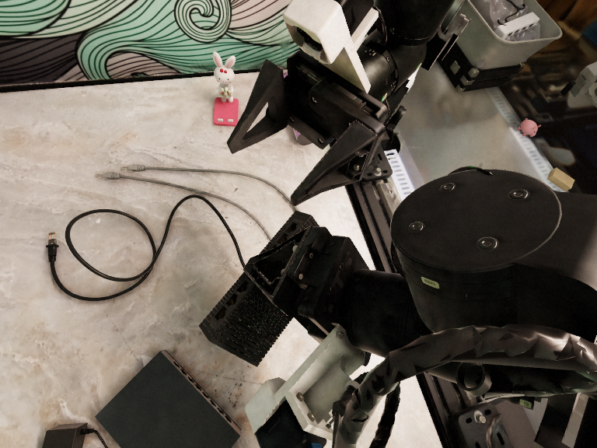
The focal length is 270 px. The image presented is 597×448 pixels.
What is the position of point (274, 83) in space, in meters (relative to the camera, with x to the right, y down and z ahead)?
(-0.020, -0.120, 0.230)

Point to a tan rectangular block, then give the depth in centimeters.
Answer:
(565, 184), 61.9 centimeters

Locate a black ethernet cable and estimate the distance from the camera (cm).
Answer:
(54,244), 42.8 cm

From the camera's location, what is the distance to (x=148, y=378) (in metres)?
0.366

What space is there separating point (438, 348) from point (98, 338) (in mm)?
480

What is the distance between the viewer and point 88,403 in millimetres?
369

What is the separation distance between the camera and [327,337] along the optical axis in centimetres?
18.0

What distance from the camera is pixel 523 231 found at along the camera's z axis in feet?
0.296

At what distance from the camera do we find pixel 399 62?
0.814 ft

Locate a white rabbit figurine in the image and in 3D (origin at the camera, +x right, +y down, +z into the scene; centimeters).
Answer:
(230,112), at (-14.5, -23.7, 57.4)

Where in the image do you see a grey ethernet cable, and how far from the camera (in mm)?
(113, 174), 485 mm

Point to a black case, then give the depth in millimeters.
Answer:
[469,73], 659 millimeters

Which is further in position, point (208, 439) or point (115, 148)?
point (115, 148)

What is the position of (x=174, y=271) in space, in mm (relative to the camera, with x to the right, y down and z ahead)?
(-205, 79, 447)

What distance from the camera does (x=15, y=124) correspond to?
1.657 ft

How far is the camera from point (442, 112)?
0.672 metres

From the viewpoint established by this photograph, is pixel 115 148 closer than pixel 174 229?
No

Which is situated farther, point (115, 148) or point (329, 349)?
point (115, 148)

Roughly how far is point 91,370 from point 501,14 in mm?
1038

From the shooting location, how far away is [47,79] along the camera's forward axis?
599mm
